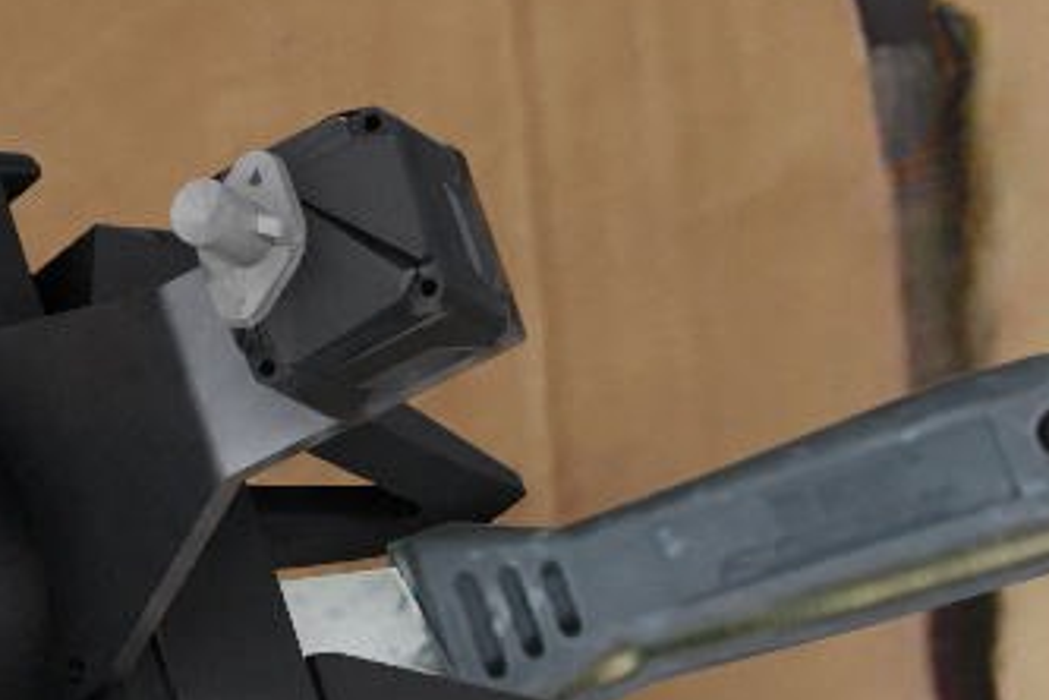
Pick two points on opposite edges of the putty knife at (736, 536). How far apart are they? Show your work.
True span ≈ 2.5 cm
Edge pixels: (717, 470), (770, 652)
Span in the image = sqrt((770 - 717)^2 + (652 - 470)^2) = 190 px
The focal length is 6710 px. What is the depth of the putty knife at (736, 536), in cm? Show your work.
Distance from the camera = focal length * true span / span in the image = 6710 * 2.5 / 190 = 88.3 cm
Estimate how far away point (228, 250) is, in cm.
73.8
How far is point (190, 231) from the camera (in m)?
0.74
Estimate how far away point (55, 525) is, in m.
0.79
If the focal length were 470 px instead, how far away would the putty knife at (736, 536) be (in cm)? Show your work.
Distance from the camera = focal length * true span / span in the image = 470 * 2.5 / 190 = 6.2 cm
